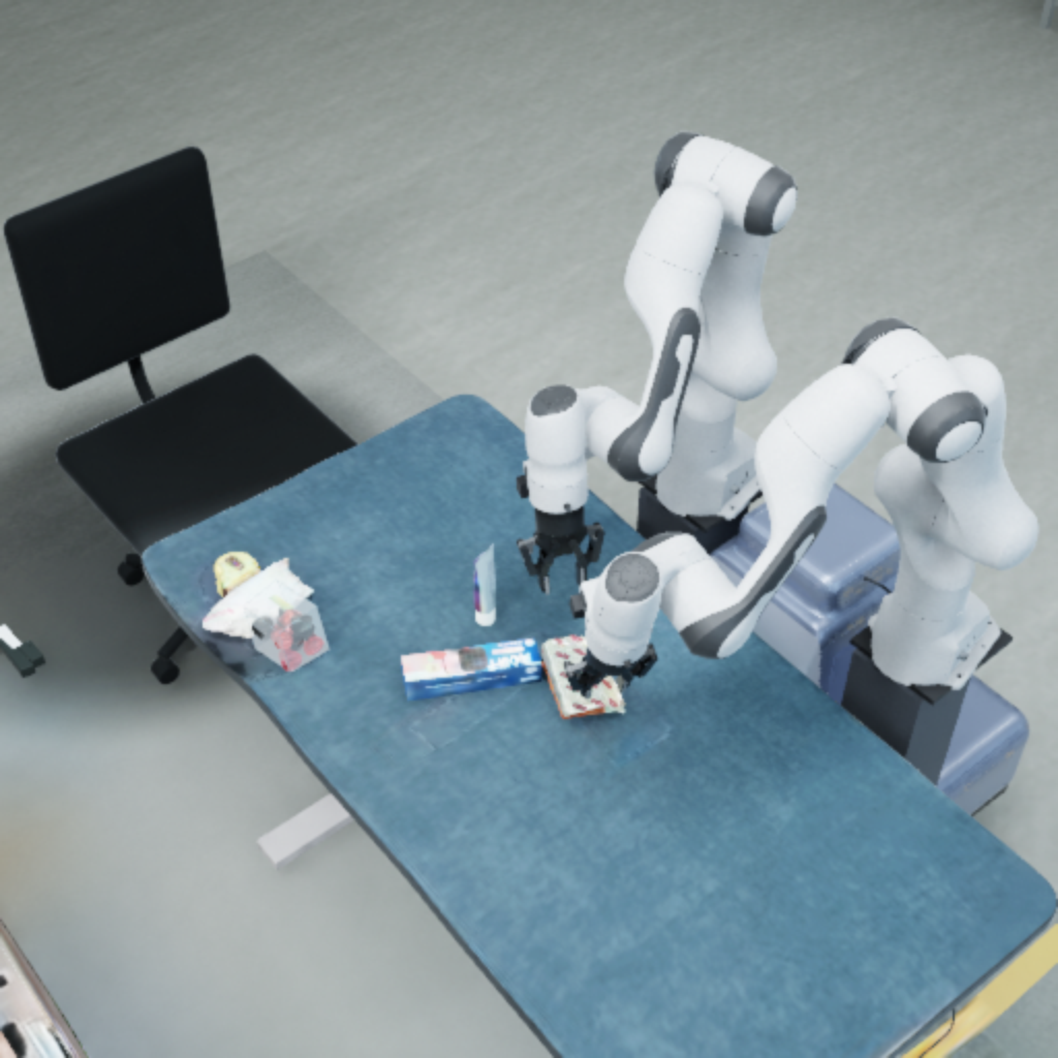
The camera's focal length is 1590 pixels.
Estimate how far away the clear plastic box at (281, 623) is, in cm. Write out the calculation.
True size ≈ 14.1 cm
Endpoints: (258, 593), (311, 660)
Size in the image = √((311 - 258)² + (660 - 593)²) = 85 px
Distance = focal length × true size / size in the image = 1590 × 14.1 / 85 = 263.8 cm
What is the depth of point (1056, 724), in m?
3.406
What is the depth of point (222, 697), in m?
3.454
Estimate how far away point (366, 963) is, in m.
3.004
